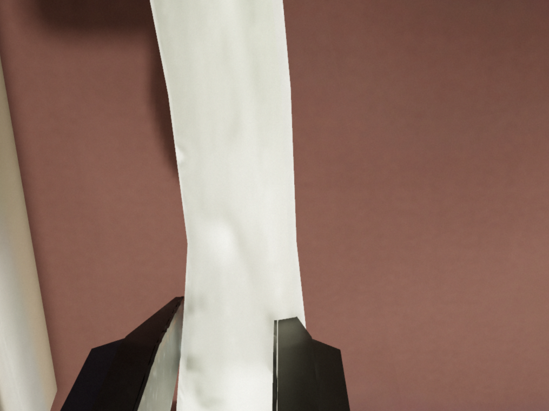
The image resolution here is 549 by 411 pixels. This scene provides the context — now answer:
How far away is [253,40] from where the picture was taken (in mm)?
108

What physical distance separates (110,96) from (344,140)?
0.296 ft

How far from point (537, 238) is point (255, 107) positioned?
0.209 meters

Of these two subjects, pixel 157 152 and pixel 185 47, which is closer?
pixel 185 47

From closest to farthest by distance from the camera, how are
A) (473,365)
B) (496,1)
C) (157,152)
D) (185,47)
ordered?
(185,47)
(496,1)
(157,152)
(473,365)

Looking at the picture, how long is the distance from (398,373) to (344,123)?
0.468 feet

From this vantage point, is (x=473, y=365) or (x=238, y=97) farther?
(x=473, y=365)

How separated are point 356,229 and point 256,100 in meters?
0.175

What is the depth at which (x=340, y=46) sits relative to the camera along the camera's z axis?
0.235 meters

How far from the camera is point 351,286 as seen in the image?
0.979ft

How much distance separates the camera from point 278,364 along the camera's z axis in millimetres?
113

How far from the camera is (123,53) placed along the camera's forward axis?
0.236m

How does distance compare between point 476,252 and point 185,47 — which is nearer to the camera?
point 185,47

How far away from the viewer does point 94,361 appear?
0.115 metres

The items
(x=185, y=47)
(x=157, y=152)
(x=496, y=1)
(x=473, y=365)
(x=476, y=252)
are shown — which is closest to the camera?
(x=185, y=47)

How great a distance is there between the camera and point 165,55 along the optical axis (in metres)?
0.112

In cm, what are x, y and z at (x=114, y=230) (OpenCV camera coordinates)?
(-6.7, 1.0, 28.0)

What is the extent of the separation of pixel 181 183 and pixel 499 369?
256 mm

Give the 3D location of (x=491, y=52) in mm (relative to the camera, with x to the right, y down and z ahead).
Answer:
(78, -55, 237)

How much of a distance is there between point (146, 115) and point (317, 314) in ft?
0.403

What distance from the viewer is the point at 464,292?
0.301m

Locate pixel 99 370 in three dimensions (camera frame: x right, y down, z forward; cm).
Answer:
(-2.9, 2.8, 11.3)

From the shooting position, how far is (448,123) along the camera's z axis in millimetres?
253
